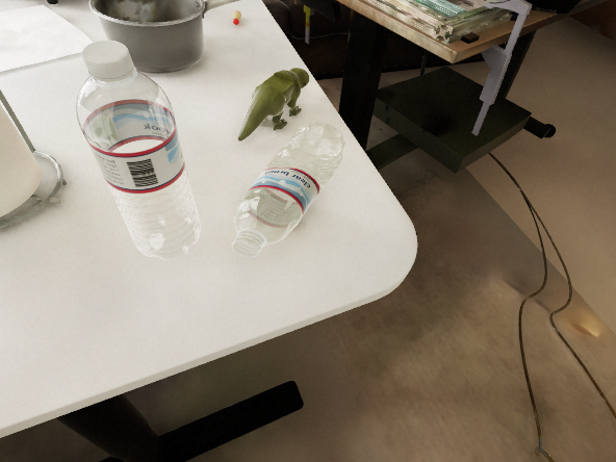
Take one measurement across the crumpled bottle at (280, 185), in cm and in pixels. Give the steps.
Real size: about 6.0 cm
Edges: (262, 171), (308, 206)
Size in the image = sqrt((308 - 262)^2 + (206 - 171)^2) = 58 px
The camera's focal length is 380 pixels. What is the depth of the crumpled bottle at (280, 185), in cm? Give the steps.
Distance from the camera = focal length * real size / size in the image = 380 * 6.0 / 58 = 39.3 cm
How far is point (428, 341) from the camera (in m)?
1.123
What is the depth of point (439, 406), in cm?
100.4
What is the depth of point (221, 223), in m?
0.406
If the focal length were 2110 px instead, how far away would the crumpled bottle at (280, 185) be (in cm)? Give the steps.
Distance from the camera = focal length * real size / size in the image = 2110 * 6.0 / 58 = 218.3 cm
